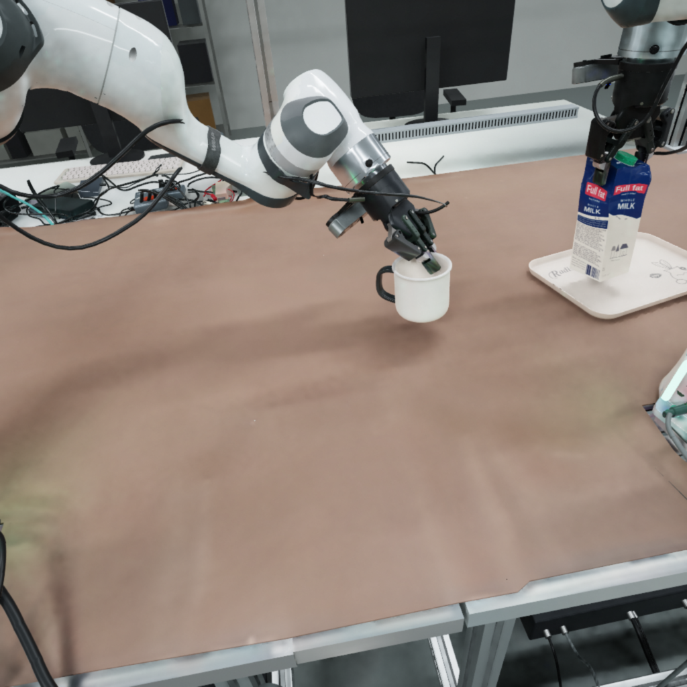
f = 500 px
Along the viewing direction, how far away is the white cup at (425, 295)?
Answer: The white cup at (425, 295) appears at a camera distance of 78.5 cm.
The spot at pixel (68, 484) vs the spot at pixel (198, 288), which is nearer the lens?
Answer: Of the spot at pixel (68, 484) and the spot at pixel (198, 288), the lower depth value goes to the spot at pixel (68, 484).
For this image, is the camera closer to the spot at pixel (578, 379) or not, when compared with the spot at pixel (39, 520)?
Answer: no
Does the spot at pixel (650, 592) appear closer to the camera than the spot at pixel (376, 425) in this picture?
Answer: no
